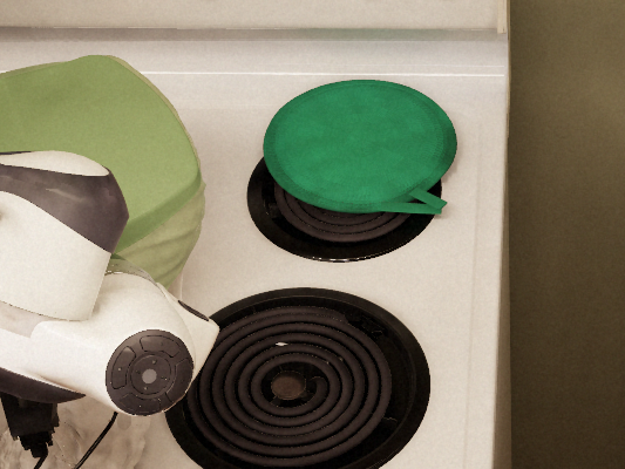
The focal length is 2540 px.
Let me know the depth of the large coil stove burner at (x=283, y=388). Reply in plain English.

About 2.34 m.

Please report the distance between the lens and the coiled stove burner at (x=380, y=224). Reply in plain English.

It's 2.47 m away.

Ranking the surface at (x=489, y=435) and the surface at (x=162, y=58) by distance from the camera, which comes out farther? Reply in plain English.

The surface at (x=162, y=58) is further away.

